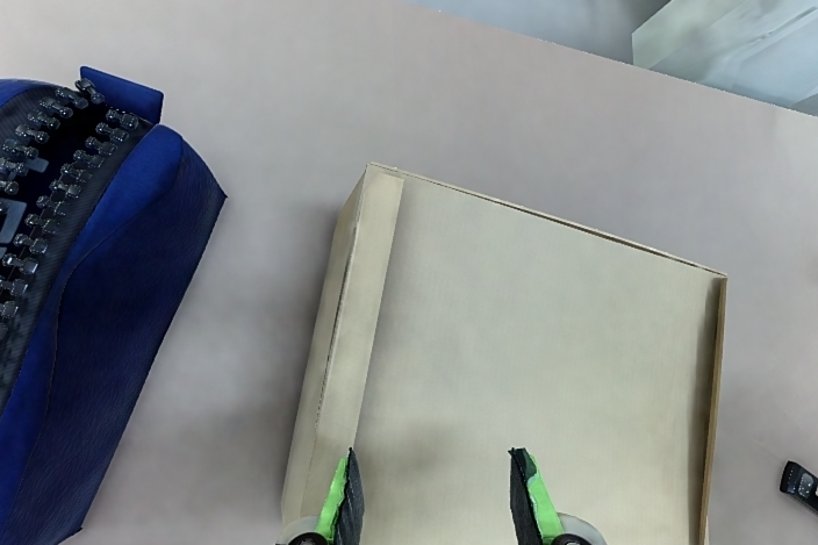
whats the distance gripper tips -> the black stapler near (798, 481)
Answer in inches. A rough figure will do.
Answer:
~18 inches.
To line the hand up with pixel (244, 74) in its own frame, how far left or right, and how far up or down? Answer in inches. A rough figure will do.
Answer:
Left 5 inches and up 7 inches.
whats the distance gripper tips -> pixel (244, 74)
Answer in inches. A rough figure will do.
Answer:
~10 inches.
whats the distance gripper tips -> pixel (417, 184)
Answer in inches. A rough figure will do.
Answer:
~5 inches.
